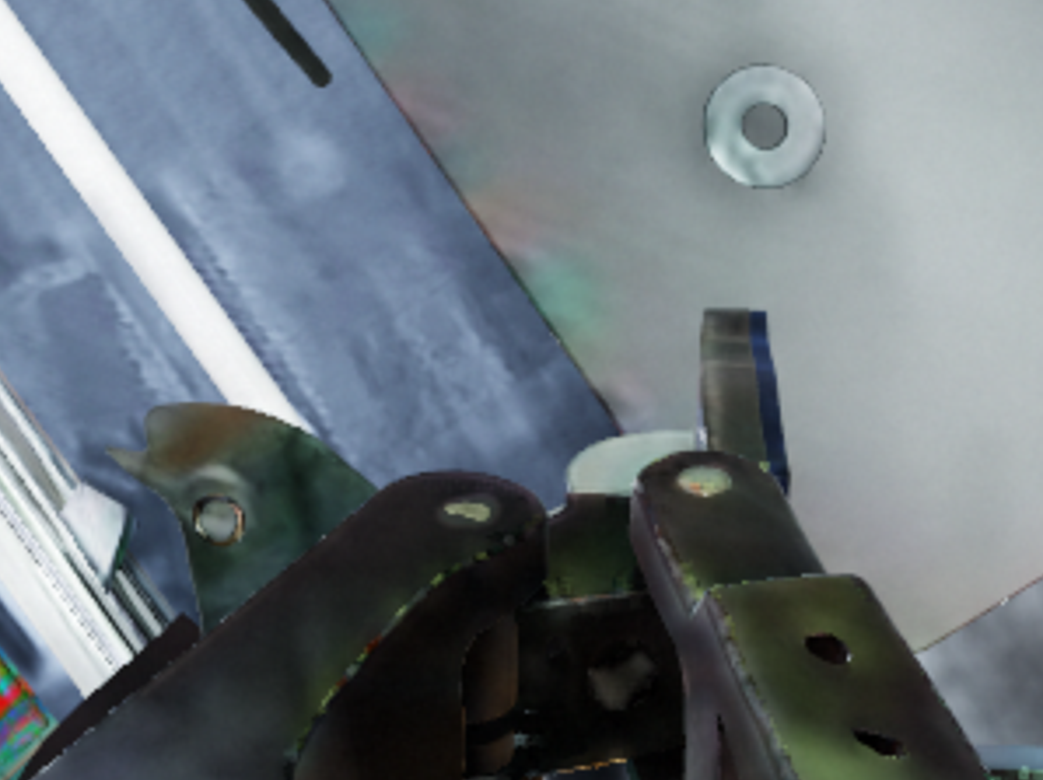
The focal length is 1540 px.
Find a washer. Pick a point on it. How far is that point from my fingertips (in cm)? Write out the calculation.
Where the fingertips would meet: pixel (911, 395), depth ≈ 17.0 cm
Washer: pixel (764, 169), depth ≈ 23.7 cm
Ahead = object depth − fingertip depth = 23.7 − 17.0 = 6.7 cm
Right of the fingertips ≈ -1.2 cm
Down from the fingertips ≈ -2.5 cm
Total distance = √(ahead² + right² + down²) = √(6.7² + (-1.2)² + (-2.5)²) = 7.3 cm
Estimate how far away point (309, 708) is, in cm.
9.3
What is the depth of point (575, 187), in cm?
23.9
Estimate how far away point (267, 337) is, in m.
1.08
